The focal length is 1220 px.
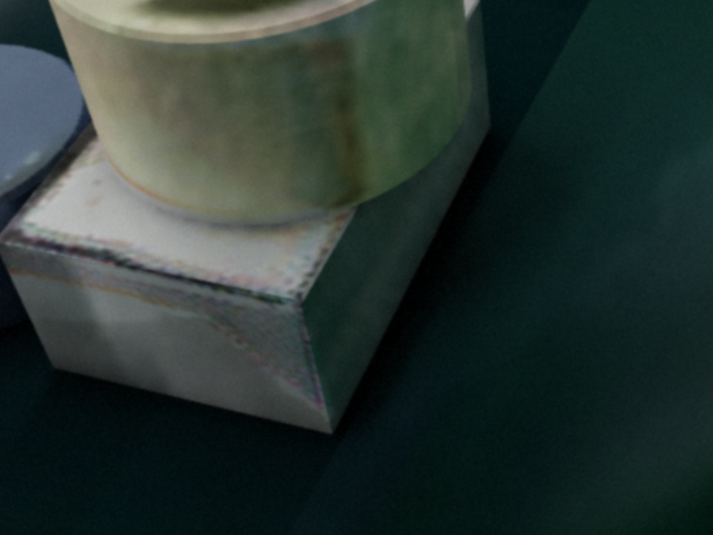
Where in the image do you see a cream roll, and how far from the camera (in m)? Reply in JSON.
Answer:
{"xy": [317, 18], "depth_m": 0.281}

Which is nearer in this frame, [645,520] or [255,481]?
[645,520]

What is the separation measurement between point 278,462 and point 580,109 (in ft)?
0.561

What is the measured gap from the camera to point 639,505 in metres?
0.312

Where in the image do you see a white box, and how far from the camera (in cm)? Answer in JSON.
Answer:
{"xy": [290, 346], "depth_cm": 31.7}

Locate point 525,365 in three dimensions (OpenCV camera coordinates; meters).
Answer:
(0.048, 0.028, 0.349)

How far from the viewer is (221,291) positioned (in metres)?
0.312

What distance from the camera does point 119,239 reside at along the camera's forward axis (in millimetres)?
328

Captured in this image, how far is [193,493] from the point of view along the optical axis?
1.099 feet

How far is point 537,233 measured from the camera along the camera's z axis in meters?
0.385

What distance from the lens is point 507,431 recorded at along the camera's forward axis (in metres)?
0.334

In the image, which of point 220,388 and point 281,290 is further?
point 220,388

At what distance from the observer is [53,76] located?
396 millimetres

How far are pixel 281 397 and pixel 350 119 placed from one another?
81 millimetres

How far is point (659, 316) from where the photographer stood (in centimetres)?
35.4

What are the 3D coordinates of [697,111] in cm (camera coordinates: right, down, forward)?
(11.8, -5.4, 41.5)

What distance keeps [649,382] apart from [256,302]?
113mm

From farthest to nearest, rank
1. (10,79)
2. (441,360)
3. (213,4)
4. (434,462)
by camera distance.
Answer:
1. (10,79)
2. (441,360)
3. (434,462)
4. (213,4)

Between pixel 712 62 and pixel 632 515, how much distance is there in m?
0.193
